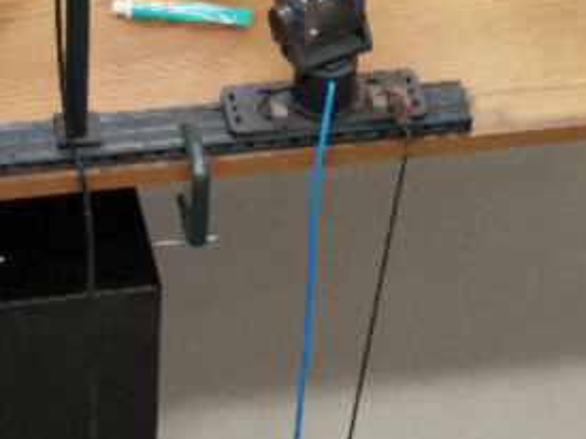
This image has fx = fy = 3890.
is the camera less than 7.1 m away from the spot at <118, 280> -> Yes.
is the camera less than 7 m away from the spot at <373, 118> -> Yes.
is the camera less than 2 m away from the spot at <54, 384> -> No.
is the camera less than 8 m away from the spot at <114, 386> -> Yes.
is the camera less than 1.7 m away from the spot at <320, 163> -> No.
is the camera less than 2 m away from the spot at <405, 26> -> No.
